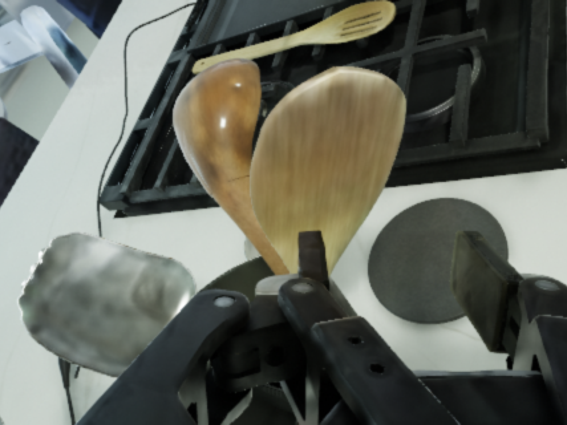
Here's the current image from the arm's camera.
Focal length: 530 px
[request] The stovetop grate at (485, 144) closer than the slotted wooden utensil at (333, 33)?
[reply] yes
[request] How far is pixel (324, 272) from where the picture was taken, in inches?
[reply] 5.5 inches
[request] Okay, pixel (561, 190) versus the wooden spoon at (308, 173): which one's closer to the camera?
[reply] the wooden spoon at (308, 173)
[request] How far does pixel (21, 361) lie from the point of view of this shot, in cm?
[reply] 64.1 centimeters
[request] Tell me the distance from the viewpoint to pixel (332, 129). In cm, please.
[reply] 18.2 centimeters
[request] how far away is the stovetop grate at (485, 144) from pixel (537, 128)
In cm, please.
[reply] 4.2 centimeters
